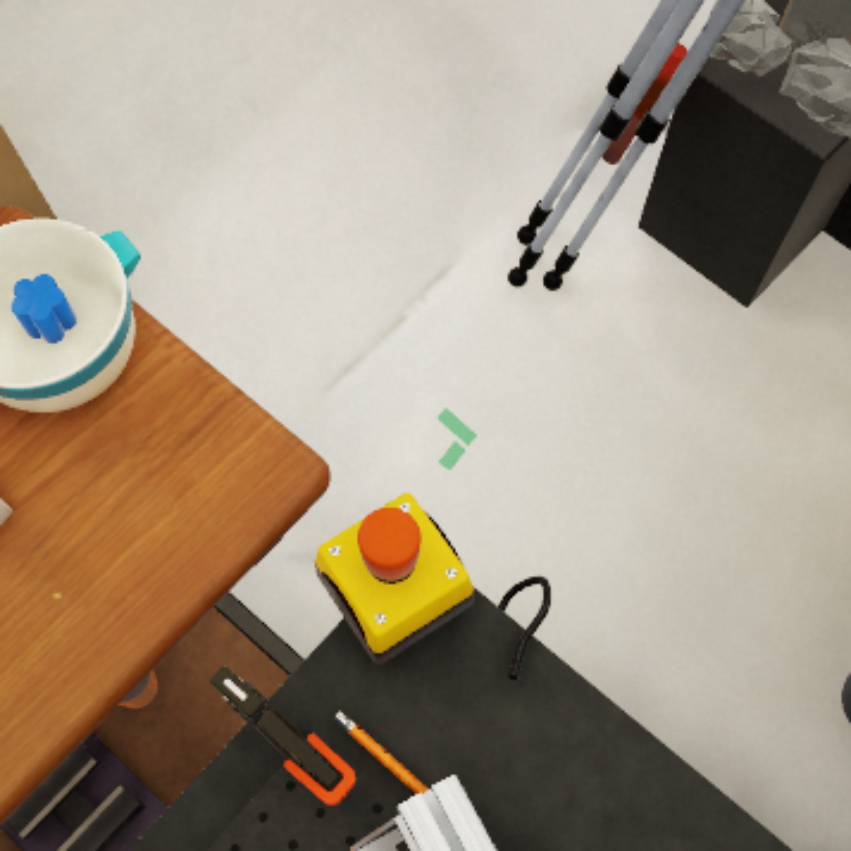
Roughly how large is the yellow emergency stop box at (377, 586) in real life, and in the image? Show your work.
Real size ≈ 8.4 cm
Edge pixels: (340, 612), (448, 540)
Size in the image = sqrt((448 - 340)^2 + (612 - 540)^2) = 130 px
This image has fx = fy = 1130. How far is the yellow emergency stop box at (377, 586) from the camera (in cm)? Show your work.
Depth = focal length * real size / size in the image = 1130 * 8.4 / 130 = 73.0 cm
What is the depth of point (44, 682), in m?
0.738
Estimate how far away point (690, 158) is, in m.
1.531
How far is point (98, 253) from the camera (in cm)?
80.3
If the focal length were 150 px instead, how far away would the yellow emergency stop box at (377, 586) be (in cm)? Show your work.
Depth = focal length * real size / size in the image = 150 * 8.4 / 130 = 9.7 cm
